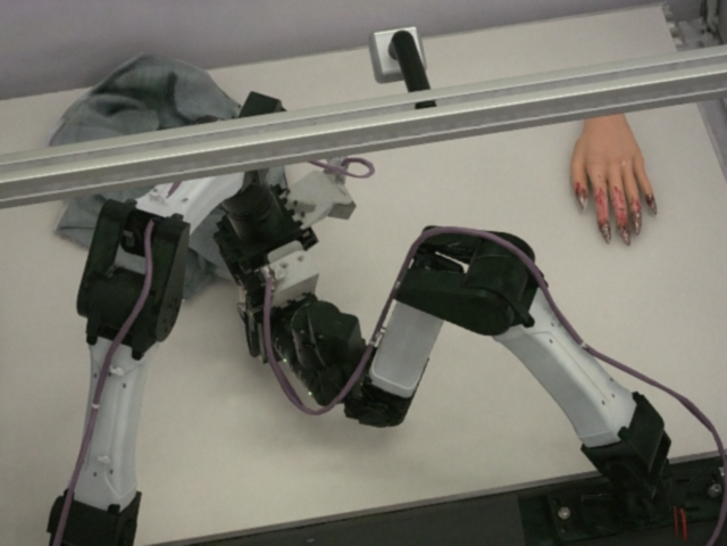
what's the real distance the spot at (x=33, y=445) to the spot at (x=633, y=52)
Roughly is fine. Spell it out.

three feet

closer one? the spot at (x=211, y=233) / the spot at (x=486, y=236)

the spot at (x=486, y=236)

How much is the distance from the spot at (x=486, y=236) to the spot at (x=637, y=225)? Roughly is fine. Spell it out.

two feet

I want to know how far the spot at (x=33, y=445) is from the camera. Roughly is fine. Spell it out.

eleven feet

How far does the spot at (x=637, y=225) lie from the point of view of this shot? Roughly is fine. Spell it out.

eleven feet

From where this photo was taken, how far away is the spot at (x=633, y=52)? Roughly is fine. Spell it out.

twelve feet

